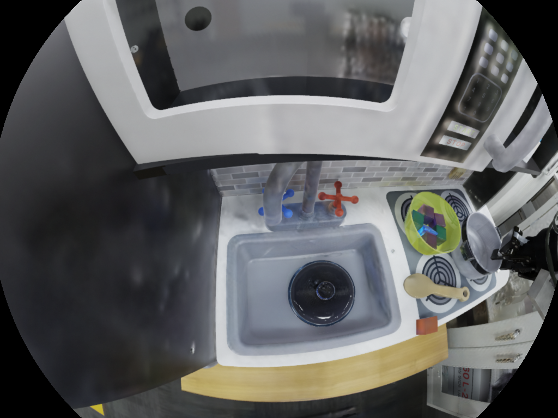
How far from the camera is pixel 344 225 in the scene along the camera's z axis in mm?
313

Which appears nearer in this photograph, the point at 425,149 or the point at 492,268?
the point at 425,149

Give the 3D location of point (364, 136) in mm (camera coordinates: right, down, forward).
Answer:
(47, -40, 98)

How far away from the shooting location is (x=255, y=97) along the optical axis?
8.8 centimetres

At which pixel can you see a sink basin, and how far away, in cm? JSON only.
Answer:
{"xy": [256, 308], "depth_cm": 31.4}

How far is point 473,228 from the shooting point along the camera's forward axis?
10.95 inches

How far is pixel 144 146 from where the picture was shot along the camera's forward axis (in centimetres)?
10.1

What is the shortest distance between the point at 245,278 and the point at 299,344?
14.8cm

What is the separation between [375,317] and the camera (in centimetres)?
27.8

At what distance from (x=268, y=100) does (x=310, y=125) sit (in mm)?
25

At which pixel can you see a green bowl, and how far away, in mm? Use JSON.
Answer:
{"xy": [441, 209], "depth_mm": 292}

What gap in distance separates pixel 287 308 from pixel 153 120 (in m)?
0.328

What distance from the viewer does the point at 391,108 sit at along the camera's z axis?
81 mm

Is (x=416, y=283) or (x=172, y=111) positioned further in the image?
(x=416, y=283)

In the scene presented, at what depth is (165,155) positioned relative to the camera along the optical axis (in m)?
0.110

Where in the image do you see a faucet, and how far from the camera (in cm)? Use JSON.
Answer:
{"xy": [277, 179], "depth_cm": 16.1}

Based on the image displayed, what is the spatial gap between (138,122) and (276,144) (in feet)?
0.269

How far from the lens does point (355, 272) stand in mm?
342

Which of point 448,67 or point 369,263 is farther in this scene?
point 369,263

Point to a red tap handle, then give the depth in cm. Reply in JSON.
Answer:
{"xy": [338, 206], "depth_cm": 26.6}

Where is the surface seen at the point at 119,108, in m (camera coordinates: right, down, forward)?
(-0.089, -0.056, 0.075)

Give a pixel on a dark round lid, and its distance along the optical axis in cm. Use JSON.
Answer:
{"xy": [331, 290], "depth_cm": 29.6}

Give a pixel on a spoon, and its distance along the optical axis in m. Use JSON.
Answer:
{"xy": [417, 282], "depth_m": 0.247}
